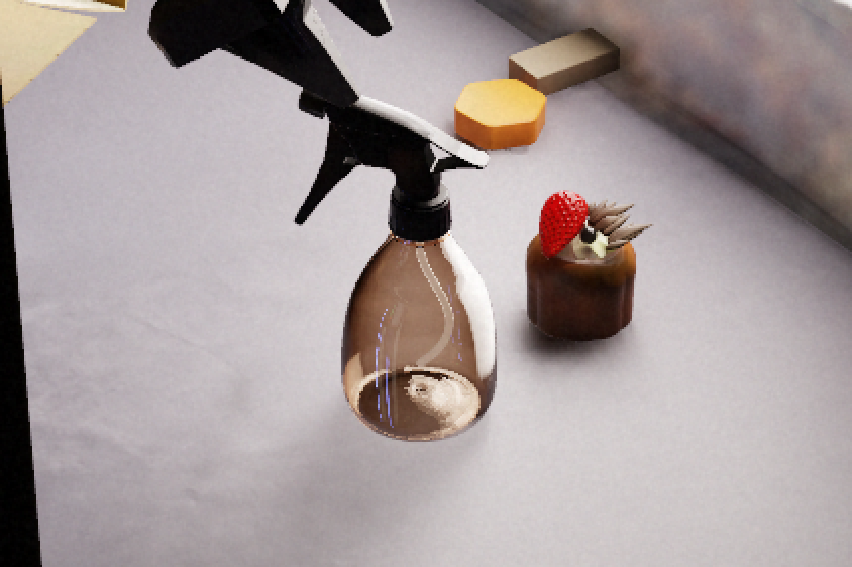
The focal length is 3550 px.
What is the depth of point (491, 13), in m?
2.068
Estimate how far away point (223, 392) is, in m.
1.762
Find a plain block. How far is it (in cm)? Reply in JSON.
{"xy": [574, 53], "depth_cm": 200.9}
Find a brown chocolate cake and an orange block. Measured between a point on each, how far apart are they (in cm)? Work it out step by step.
Brown chocolate cake: pixel (580, 275), depth ≈ 178.8 cm
Orange block: pixel (493, 126), depth ≈ 194.1 cm
Difference in the image plane ≈ 10.2 cm
Depth difference = 194.1 - 178.8 = 15.3 cm
Straight-line distance = √(difference in the image plane² + depth difference²) = √(10.2² + 15.3²) = 18.4 cm
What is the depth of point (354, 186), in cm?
191.5
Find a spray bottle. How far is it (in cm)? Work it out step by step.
Position in the image: (439, 295)
Edge pixels: (343, 335), (496, 335)
Span in pixels = 496 - 343 = 153 px
Actual span ≈ 7.4 cm
Distance = focal length × actual span / span in pixels = 3550 × 7.4 / 153 = 171.7 cm
